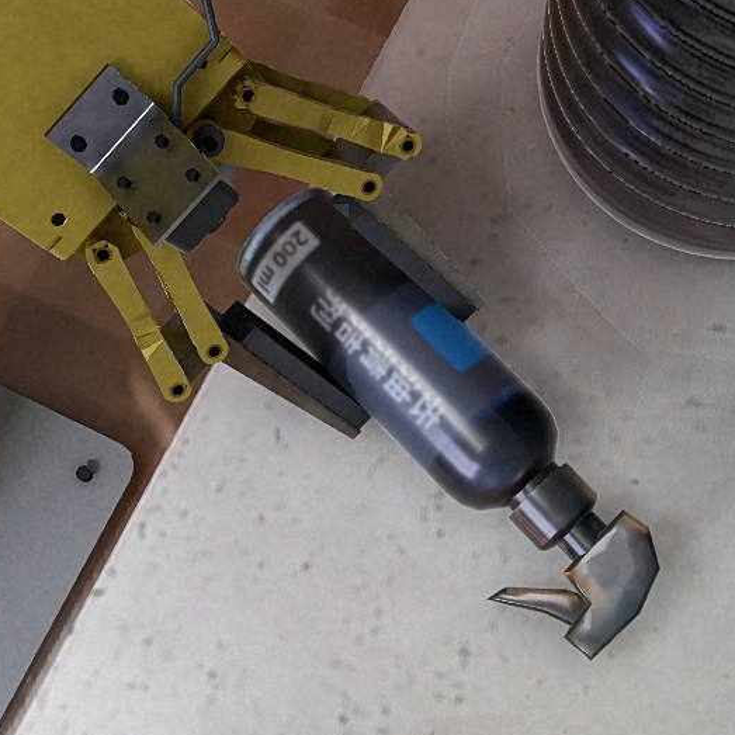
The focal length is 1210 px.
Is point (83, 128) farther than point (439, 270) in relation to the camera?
No

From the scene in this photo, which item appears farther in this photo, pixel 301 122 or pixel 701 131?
pixel 701 131

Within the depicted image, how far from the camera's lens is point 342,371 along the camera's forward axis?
44.7 centimetres

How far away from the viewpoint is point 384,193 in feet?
1.328

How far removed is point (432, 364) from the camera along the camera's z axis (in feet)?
1.412

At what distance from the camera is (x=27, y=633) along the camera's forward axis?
1.208m

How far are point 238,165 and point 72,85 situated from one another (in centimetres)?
5.9

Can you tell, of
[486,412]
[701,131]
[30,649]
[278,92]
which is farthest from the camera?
[30,649]

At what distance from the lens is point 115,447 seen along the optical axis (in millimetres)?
1258

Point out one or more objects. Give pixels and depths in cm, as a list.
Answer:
- small black spray bottle [464, 412]: 42.5 cm

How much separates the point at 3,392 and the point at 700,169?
100.0cm

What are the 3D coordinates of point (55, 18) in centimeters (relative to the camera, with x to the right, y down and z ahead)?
(-8.4, -9.4, 32.2)

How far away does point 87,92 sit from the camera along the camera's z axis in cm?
33.4

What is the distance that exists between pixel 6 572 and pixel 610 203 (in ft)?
3.025

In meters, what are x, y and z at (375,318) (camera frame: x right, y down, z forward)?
(0.003, -0.018, 0.436)

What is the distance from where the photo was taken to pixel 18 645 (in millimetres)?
1204

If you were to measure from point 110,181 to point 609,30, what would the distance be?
170 millimetres

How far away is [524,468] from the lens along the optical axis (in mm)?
426
